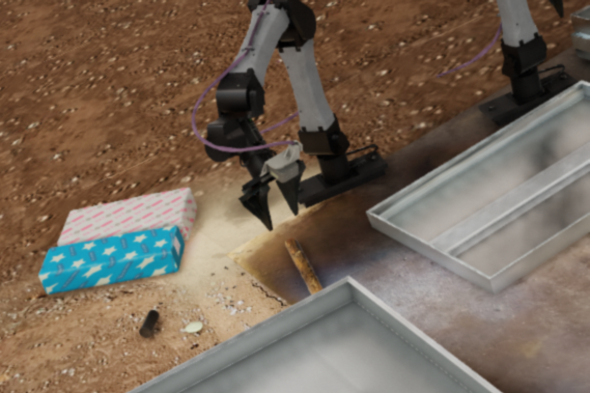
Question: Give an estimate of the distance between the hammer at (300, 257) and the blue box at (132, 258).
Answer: 0.37 metres

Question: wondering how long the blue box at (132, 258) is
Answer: 0.31 metres

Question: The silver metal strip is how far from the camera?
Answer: 2.67 metres

